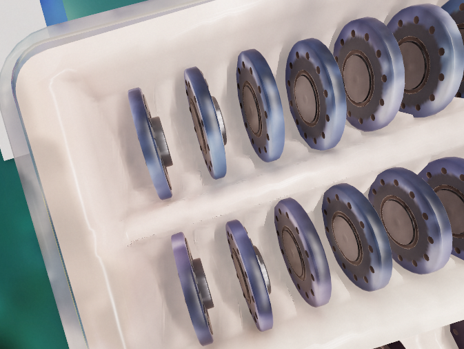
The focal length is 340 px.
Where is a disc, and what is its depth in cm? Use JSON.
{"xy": [314, 109], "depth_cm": 12.6}
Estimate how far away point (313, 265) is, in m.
0.111
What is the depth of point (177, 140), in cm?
14.6
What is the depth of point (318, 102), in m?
0.122
